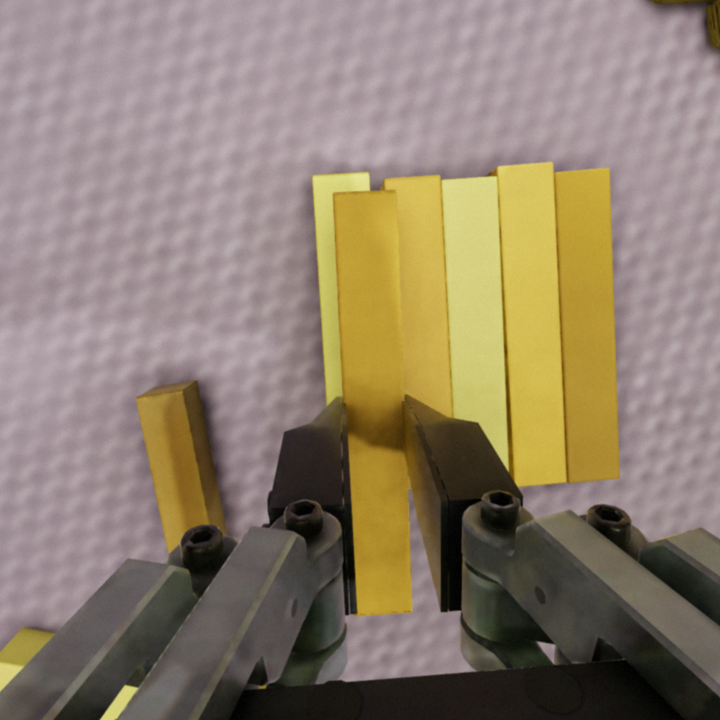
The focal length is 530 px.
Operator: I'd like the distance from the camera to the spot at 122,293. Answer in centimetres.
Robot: 17 cm
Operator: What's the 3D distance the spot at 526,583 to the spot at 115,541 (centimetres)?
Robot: 17 cm
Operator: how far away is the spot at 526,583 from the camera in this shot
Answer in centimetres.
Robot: 6 cm
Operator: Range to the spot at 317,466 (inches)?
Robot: 4 in
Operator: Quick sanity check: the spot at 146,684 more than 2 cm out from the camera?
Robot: yes
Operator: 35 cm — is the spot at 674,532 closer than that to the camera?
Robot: yes
